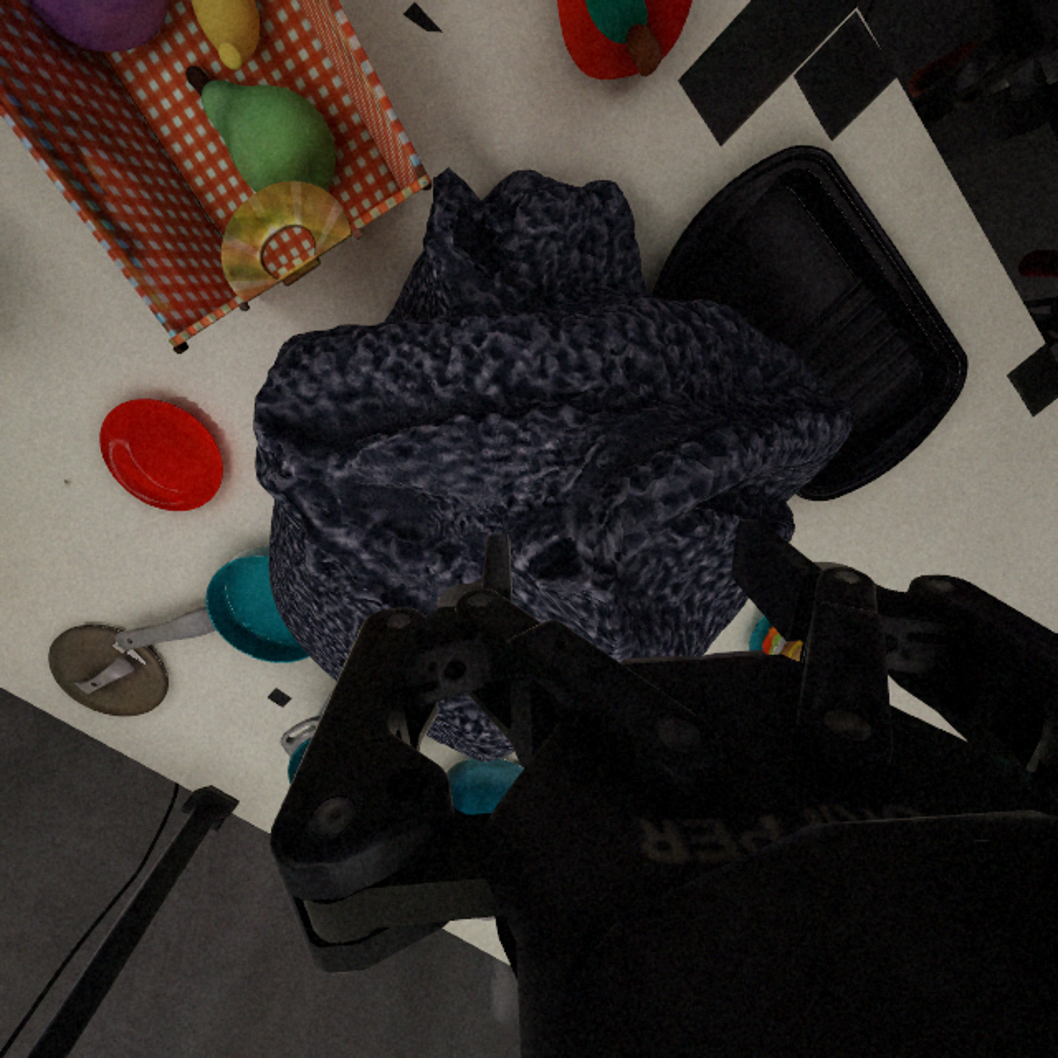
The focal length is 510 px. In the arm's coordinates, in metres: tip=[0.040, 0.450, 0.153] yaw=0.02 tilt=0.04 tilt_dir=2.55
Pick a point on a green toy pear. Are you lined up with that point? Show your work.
Green toy pear: at (266, 114)
Spot straight below the gripper: (591, 483)
Error right in the image ≈ -0.169 m
Error up in the image ≈ 0.185 m
Image right, in the arm's axes = (cos(yaw), sin(yaw)) = (cos(0.02), sin(0.02)) = (1.000, 0.020)
Image up, in the arm's axes = (-sin(yaw), cos(yaw)) = (-0.020, 1.000)
Move = error right × image right + error up × image up = -0.169 × (1.000, 0.020) + 0.185 × (-0.020, 1.000) = (-0.173, 0.182) m
New position = tip + move = (0.040, 0.450) + (-0.173, 0.182) = (-0.133, 0.632) m
Length of the move = √((-0.173)² + 0.182²) = 0.251 m
Lined up (within 0.02 m)? 0.251 ≥ 0.02, so no
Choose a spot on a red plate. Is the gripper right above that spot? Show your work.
Red plate: at (176, 471)
Spot straight below the gripper: (591, 483)
Error right in the image ≈ -0.327 m
Error up in the image ≈ -0.037 m (as if seen from straight overhead; perspective puts the point's pixel above the landing spot)
Image right, in the arm's axes = (cos(yaw), sin(yaw)) = (cos(0.02), sin(0.02)) = (1.000, 0.020)
Image up, in the arm's axes = (-sin(yaw), cos(yaw)) = (-0.020, 1.000)
Move = error right × image right + error up × image up = -0.327 × (1.000, 0.020) + (-0.037) × (-0.020, 1.000) = (-0.326, -0.044) m
New position = tip + move = (0.040, 0.450) + (-0.326, -0.044) = (-0.286, 0.406) m
Length of the move = √((-0.326)² + (-0.044)²) = 0.329 m
Lined up (within 0.02 m)? 0.329 ≥ 0.02, so no
